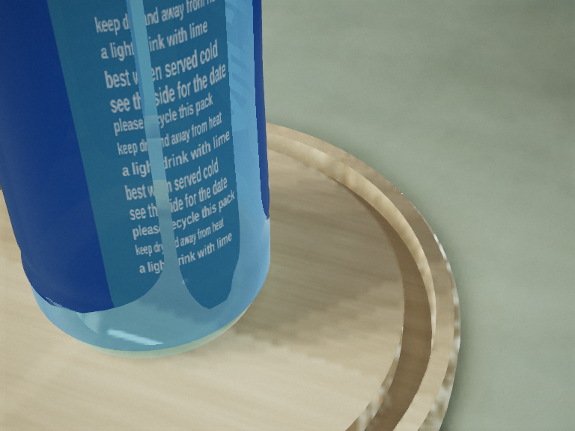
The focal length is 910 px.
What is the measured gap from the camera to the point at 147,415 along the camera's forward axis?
22.6 cm

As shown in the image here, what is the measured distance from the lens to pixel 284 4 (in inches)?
15.89

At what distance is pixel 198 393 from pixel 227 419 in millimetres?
11

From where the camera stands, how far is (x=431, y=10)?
39.8cm

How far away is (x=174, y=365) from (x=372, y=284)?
6.1 centimetres

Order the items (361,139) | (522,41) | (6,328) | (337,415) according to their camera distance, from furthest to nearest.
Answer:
(522,41) → (361,139) → (6,328) → (337,415)

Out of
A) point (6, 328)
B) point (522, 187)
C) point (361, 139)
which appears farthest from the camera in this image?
point (361, 139)

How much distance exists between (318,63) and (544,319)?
0.494 feet

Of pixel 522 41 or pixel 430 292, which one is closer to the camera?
pixel 430 292

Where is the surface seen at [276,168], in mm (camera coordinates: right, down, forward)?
(-4, -15, 296)

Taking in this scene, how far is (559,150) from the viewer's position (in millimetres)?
326

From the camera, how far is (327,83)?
358 millimetres

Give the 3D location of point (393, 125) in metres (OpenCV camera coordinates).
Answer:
(0.039, -0.034, 0.338)

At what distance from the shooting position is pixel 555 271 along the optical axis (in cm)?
28.2

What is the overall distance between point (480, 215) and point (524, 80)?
0.083 meters

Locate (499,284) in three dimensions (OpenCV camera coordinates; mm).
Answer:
(65, 21, 279)

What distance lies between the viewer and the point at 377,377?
234mm

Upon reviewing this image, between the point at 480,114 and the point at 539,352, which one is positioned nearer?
the point at 539,352

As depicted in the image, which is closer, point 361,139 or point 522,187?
point 522,187

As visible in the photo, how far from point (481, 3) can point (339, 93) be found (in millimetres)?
94

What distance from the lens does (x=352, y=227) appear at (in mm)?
275

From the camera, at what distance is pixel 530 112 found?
34.3 cm

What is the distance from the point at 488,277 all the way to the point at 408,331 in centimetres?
4.0
